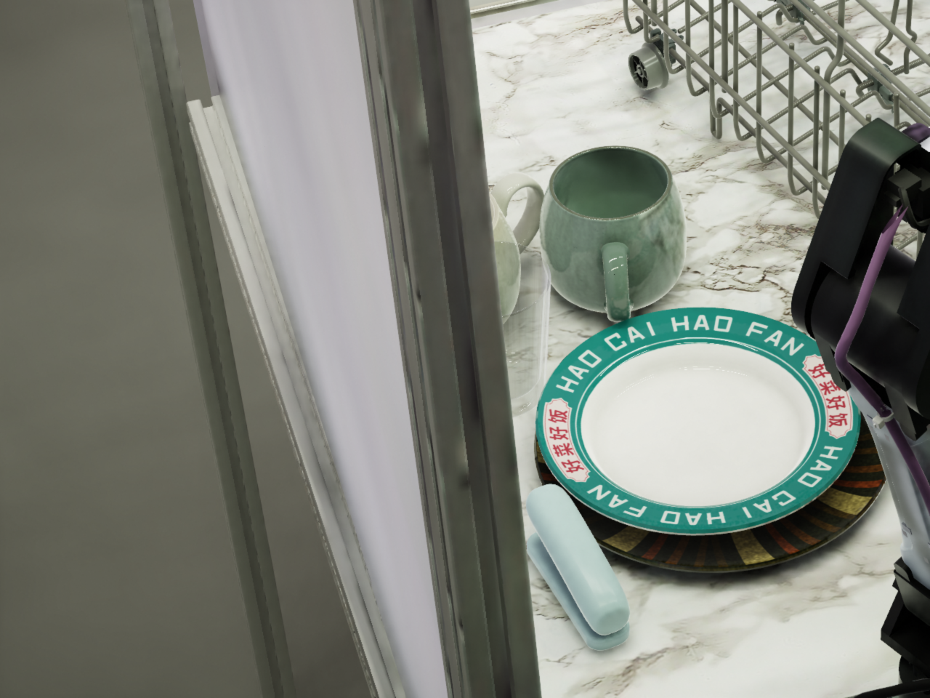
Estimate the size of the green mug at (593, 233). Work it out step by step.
Physical size ≈ 9.8 cm
Edges: (539, 233), (686, 233)
Size in pixels = 686 - 539 = 147 px
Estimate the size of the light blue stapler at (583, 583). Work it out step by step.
Physical size ≈ 10.9 cm
Edges: (530, 493), (619, 645)
Size in pixels = √((619 - 530)² + (645 - 493)²) = 176 px
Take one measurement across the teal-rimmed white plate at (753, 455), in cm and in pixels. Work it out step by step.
Physical size ≈ 20.5 cm
Edges: (535, 420), (860, 420)
Size in pixels = 860 - 535 = 325 px
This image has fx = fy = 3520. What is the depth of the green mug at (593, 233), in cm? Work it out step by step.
Distance from the camera = focal length × physical size / size in pixels = 3520 × 9.8 / 147 = 234.7 cm
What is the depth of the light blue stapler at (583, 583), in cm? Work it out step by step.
Distance from the camera = focal length × physical size / size in pixels = 3520 × 10.9 / 176 = 218.0 cm
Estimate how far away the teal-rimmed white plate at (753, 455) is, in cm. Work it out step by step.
Distance from the camera = focal length × physical size / size in pixels = 3520 × 20.5 / 325 = 222.0 cm
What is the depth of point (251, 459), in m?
2.90
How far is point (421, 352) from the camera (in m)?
1.28
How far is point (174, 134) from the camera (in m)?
2.67
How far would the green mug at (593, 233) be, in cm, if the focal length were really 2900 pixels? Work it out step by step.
Distance from the camera = focal length × physical size / size in pixels = 2900 × 9.8 / 147 = 193.3 cm
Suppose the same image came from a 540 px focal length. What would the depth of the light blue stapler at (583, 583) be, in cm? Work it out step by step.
Distance from the camera = focal length × physical size / size in pixels = 540 × 10.9 / 176 = 33.4 cm
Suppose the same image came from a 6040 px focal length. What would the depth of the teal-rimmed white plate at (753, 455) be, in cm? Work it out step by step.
Distance from the camera = focal length × physical size / size in pixels = 6040 × 20.5 / 325 = 381.0 cm
